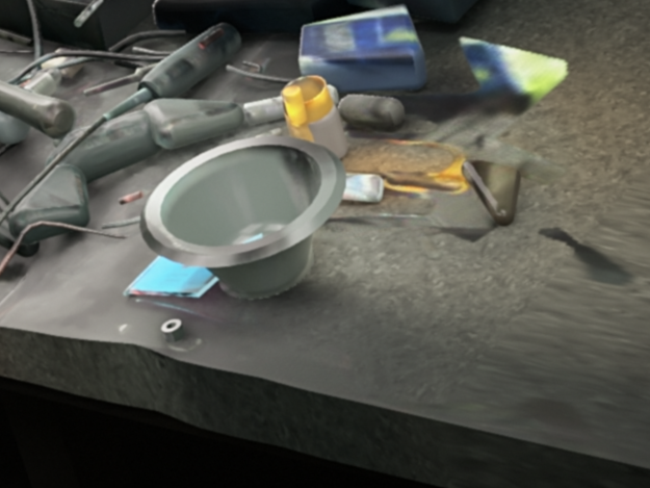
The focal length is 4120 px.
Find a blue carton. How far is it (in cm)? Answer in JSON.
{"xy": [390, 45], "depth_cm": 426.8}
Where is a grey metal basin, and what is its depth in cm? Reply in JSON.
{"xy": [201, 213], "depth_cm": 409.3}
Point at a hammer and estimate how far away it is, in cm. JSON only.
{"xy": [22, 105], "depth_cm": 435.9}
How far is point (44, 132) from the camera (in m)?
4.327
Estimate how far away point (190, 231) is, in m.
4.075
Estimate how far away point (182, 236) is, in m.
4.057
